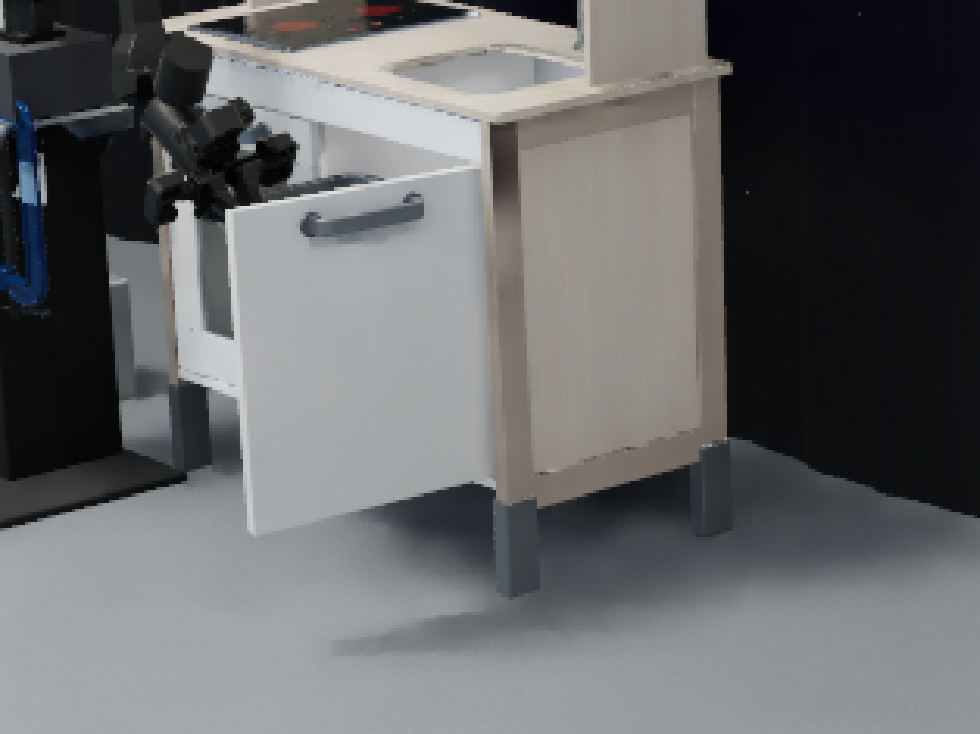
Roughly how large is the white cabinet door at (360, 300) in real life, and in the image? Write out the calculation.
True size ≈ 35.7 cm
Edge pixels: (352, 188), (375, 505)
Size in the image = √((375 − 352)² + (505 − 188)²) = 318 px
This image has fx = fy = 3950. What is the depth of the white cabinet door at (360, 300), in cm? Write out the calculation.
Depth = focal length × true size ÷ size in the image = 3950 × 35.7 ÷ 318 = 443.4 cm
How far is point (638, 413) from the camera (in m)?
4.524
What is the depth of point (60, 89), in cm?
468.9
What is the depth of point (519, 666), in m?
4.249
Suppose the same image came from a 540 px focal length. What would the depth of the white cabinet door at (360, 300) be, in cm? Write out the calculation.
Depth = focal length × true size ÷ size in the image = 540 × 35.7 ÷ 318 = 60.6 cm
